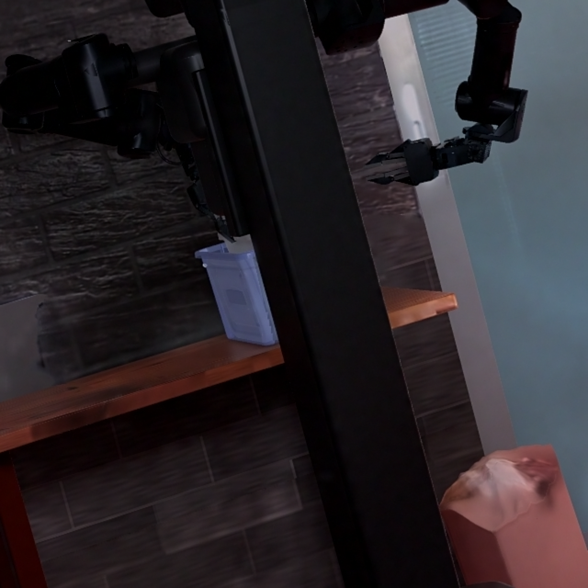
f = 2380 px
- Estimate depth: pixel (x=436, y=165).
A) 4.55m
B) 9.59m
- A) 4.55m
- I want to know how far pixel (x=102, y=34) is from the camera.
A) 42.91m
B) 19.58m
C) 8.93m
D) 4.07m
- D) 4.07m
- How far away does pixel (x=378, y=18) sit from the point where this was shot?
A) 7.77m
B) 4.19m
- B) 4.19m
- Range to pixel (x=226, y=149)?
A) 4.01m
B) 5.67m
- A) 4.01m
- How far is pixel (x=226, y=149) from pixel (x=313, y=175)?
A) 0.20m
B) 0.38m
C) 0.70m
D) 0.11m
- A) 0.20m
